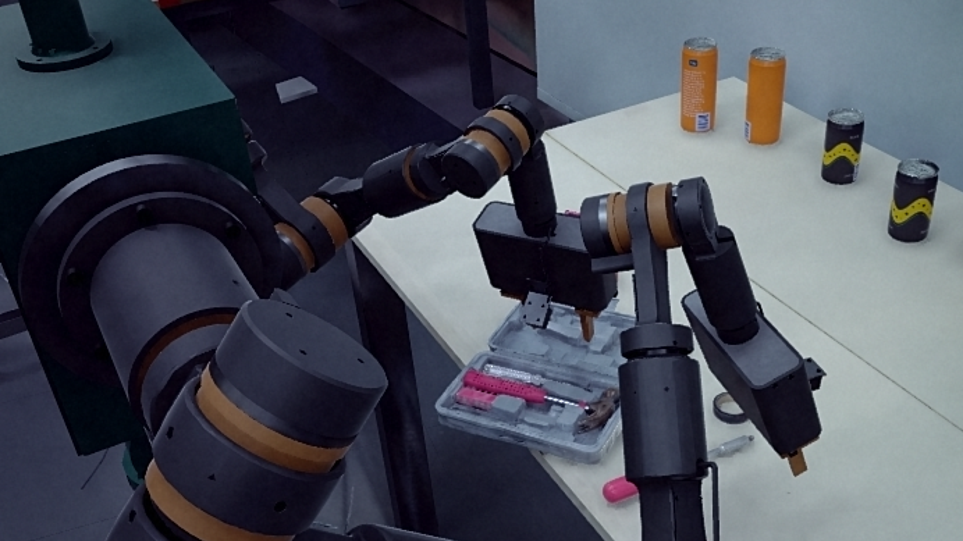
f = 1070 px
How far should the jaws open to grab the black can at x=912, y=173?
about 0.05 m
how long is the thing, the black can at x=912, y=173
about 0.11 m
Checking: how far is the pink hammer from my camera right now?
about 1.21 m
